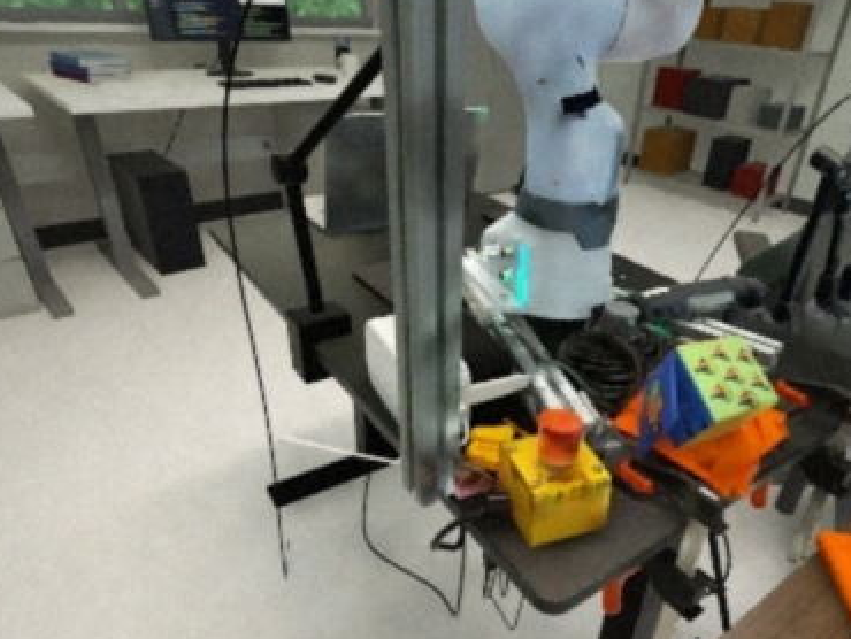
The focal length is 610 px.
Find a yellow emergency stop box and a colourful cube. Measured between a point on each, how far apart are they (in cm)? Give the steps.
Yellow emergency stop box: pixel (541, 490), depth ≈ 48.5 cm
Colourful cube: pixel (718, 378), depth ≈ 55.2 cm
Gap in the image plane ≈ 18.9 cm
Depth gap = 55.2 − 48.5 = 6.7 cm
Distance = √(gap in the image plane² + depth gap²) = √(18.9² + 6.7²) = 20.1 cm
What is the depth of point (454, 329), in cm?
46.7
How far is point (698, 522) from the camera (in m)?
0.525
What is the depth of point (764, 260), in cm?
106.3
